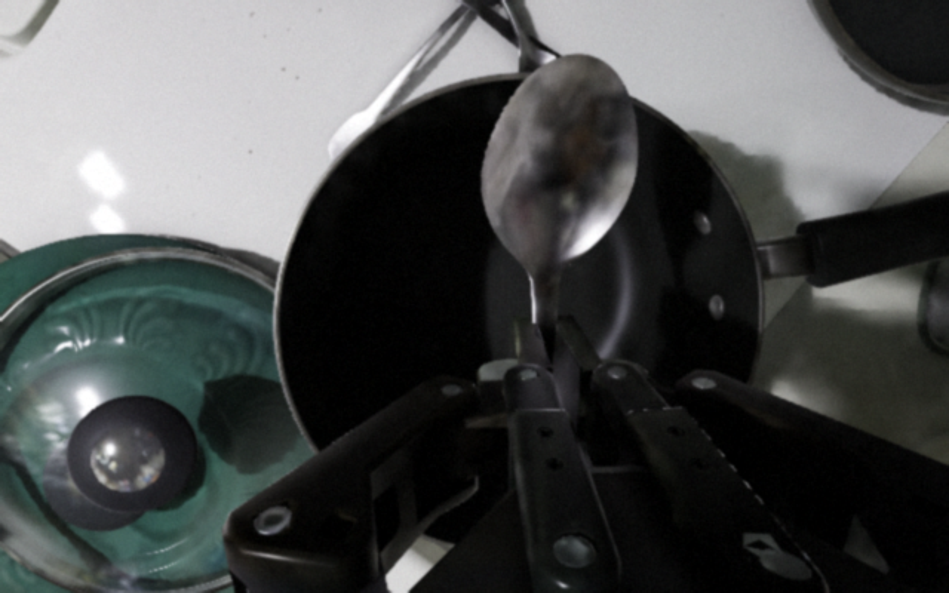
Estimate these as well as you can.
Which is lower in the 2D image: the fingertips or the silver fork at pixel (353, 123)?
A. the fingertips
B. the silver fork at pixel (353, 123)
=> A.
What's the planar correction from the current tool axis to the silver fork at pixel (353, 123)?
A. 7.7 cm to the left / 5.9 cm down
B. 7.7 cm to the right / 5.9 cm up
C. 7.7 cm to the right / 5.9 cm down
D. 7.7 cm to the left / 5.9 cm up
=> D.
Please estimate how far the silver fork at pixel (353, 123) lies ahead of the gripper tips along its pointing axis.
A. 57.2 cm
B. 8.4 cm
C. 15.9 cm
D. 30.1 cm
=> C.
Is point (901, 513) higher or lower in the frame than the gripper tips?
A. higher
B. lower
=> B.
